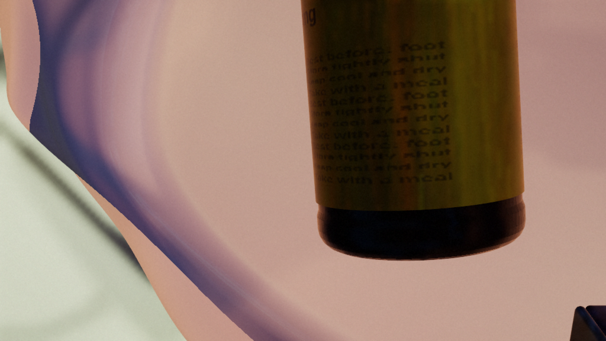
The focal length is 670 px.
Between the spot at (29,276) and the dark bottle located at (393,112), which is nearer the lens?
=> Should be the dark bottle located at (393,112).
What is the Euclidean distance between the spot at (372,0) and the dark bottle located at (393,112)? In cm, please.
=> Somewhere around 2.3 centimeters.
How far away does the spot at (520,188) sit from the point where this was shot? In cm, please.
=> Maybe 14.8 centimeters.
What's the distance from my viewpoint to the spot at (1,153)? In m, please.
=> Depth: 0.230 meters.
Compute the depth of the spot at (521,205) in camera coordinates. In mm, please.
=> Depth: 150 millimeters.
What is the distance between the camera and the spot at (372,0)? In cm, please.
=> 13.5 centimeters, roughly.
